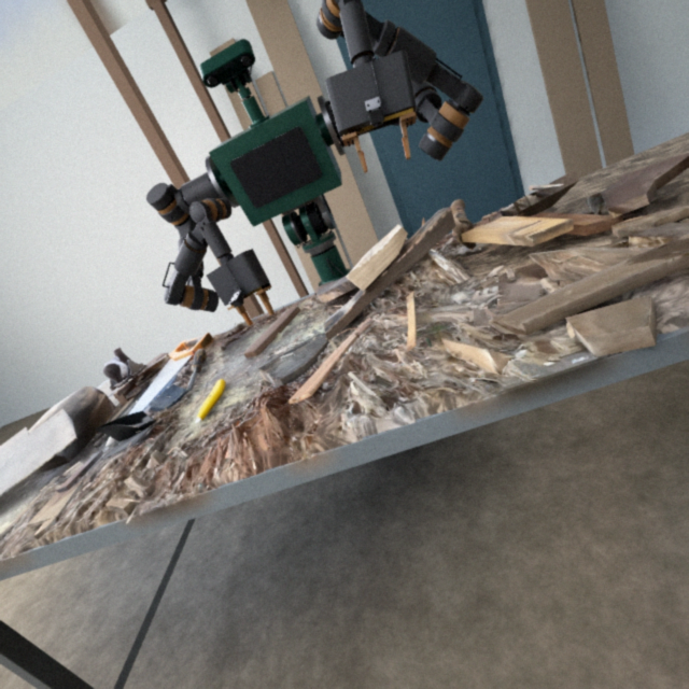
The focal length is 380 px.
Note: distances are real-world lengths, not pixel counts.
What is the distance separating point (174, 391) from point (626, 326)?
35.26 inches

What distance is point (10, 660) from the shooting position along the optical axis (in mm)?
741

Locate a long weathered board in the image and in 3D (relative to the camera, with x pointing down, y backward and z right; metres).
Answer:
(669, 253), at (-0.117, -0.490, 0.418)

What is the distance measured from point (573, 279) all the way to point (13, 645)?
1.234 metres

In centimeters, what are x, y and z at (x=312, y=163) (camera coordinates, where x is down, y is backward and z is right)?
(-53.3, -111.7, -9.3)

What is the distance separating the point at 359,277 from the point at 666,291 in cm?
47.9

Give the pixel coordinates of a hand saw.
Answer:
(180, 353)

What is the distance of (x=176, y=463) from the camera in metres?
0.633

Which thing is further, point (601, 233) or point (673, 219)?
point (601, 233)

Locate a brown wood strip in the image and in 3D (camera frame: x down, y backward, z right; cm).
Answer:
(256, 348), at (1.0, -96.4, -22.3)

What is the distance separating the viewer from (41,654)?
78.8cm

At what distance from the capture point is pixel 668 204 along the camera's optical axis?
68.3 cm

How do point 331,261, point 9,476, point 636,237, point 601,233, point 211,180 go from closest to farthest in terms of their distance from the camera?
point 636,237 → point 601,233 → point 9,476 → point 211,180 → point 331,261

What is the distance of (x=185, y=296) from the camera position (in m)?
1.103

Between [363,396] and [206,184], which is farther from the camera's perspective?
[206,184]

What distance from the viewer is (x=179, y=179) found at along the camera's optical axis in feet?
6.960

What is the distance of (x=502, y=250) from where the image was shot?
32.28 inches

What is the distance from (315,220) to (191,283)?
44.7 cm

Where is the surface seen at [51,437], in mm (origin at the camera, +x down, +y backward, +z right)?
(213, -868, -670)

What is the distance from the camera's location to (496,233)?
2.407 feet

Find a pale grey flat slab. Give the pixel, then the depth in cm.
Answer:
(12, 460), 85.3 cm
